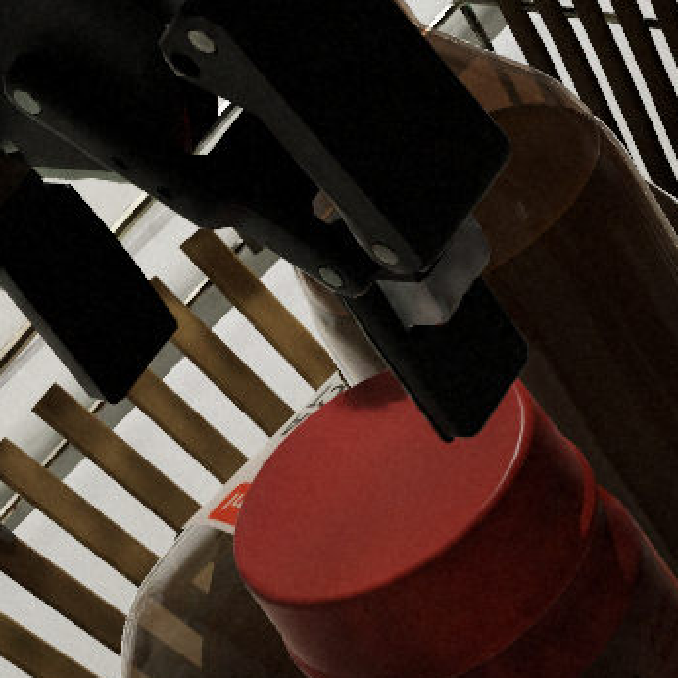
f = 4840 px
Work out which of the point at (38, 437) and the point at (8, 118) is closer to the camera.
A: the point at (38, 437)
B: the point at (8, 118)
B: the point at (8, 118)
Camera-to-point at (55, 528) range?
A: 1.168 meters
B: 0.719 meters
A: 1.168 meters
How far away does the point at (443, 144) sit from the point where this was shot?
A: 3.382 meters
B: 1.606 meters
C: 0.762 meters
C: 0.762 meters
How far back from the lens is the point at (316, 667)?
A: 0.853 meters
B: 1.565 meters
A: 0.853 meters
how far is it the point at (55, 528) to the point at (42, 79)
A: 0.182 meters
B: 0.038 meters
C: 0.397 meters
D: 0.083 meters
C: 0.397 meters
What's the camera's distance to the point at (187, 273)?
A: 1.217 meters
B: 0.710 meters
C: 0.414 meters
D: 0.241 meters
A: 1.217 meters
So how far is the point at (316, 667) from the point at (38, 437)?
A: 0.694 meters
B: 0.358 meters
B: 0.358 meters
Calculate the distance from the point at (8, 118) to the point at (443, 144).
A: 0.087 meters
B: 0.042 meters
A: 0.087 meters
